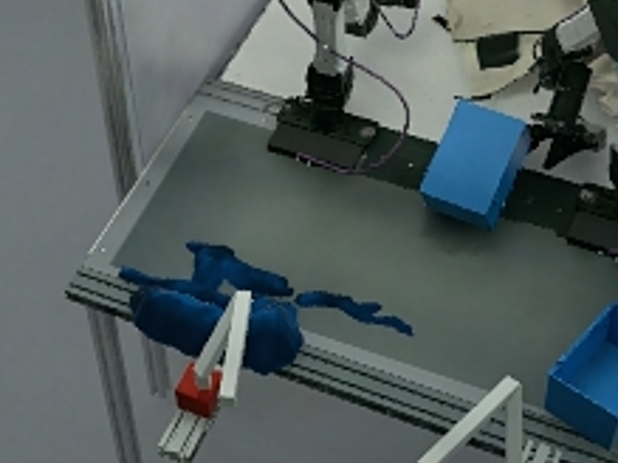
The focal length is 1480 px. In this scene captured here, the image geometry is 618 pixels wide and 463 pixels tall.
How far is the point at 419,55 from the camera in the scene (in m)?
3.145

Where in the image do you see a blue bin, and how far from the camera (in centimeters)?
(475, 159), 275.9 centimeters

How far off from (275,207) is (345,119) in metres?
0.251

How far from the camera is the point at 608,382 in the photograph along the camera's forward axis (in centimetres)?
260.6

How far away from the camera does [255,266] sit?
109.48 inches

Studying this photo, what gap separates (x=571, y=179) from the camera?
9.568 feet

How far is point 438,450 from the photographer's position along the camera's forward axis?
7.237ft

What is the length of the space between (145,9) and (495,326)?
85.9cm

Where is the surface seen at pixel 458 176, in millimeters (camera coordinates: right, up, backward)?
(274, 101, -2758)

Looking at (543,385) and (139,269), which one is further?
(139,269)

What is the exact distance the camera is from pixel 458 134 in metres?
2.778

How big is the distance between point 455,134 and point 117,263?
2.223 ft

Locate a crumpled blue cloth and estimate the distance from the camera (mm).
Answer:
(272, 326), 2588 mm

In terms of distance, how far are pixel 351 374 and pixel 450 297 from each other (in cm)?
24.6

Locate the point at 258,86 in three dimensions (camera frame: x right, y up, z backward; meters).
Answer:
(-0.106, 0.303, -3.093)

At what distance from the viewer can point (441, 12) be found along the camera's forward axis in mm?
3229

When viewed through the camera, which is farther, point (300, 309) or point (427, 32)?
point (427, 32)

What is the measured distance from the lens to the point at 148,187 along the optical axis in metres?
2.911
